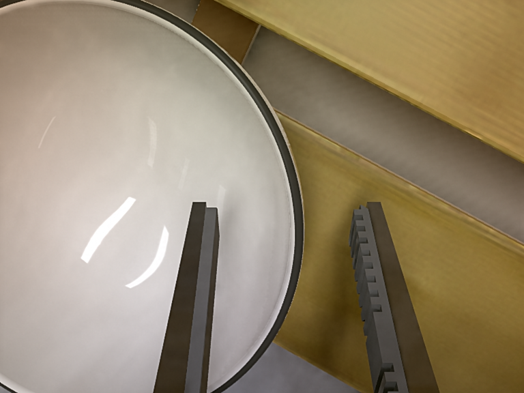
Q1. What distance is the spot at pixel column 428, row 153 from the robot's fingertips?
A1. 0.138 m

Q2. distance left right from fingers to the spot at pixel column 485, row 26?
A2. right by 0.046 m

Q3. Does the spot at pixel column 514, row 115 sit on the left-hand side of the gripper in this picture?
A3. nope

